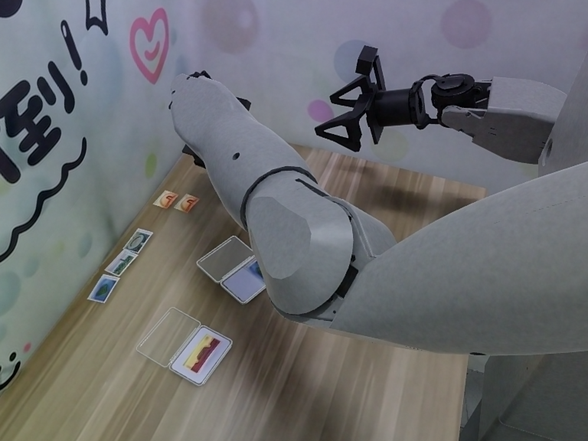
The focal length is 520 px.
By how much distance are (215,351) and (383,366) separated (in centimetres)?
24.1

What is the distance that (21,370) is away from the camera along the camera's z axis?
739 mm

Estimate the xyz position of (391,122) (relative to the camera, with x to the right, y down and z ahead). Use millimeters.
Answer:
(156, -156, 837)

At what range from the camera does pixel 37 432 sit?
0.680 meters

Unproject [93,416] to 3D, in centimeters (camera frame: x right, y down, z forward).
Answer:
(-26.7, 26.0, 69.6)

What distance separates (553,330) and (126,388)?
0.590m

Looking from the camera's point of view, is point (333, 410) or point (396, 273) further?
point (333, 410)

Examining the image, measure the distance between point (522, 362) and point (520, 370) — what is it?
0.040 feet

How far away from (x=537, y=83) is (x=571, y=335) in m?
0.579

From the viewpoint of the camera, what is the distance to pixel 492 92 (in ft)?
2.521

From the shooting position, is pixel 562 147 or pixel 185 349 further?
pixel 185 349

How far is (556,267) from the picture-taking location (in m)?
0.292

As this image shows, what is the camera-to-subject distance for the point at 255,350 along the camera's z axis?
764 millimetres

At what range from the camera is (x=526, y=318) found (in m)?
0.310

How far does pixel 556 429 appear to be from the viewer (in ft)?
2.369

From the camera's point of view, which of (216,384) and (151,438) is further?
(216,384)

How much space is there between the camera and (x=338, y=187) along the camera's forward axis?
100.0 cm
